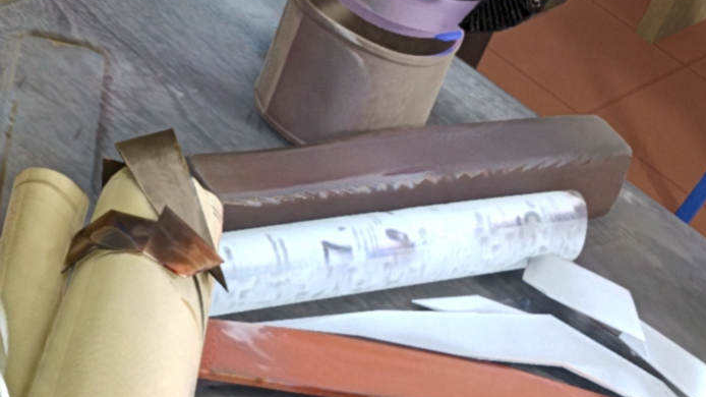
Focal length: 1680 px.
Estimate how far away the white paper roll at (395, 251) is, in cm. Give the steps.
True span ≈ 3.7 cm
Endpoints: (389, 210), (401, 285)
Span in the image = √((401 - 389)² + (285 - 210)²) = 76 px
Depth = focal length · true span / span in the image = 1680 · 3.7 / 76 = 81.8 cm
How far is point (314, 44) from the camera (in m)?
0.874
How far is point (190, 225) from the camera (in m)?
0.678
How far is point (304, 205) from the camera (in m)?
0.792
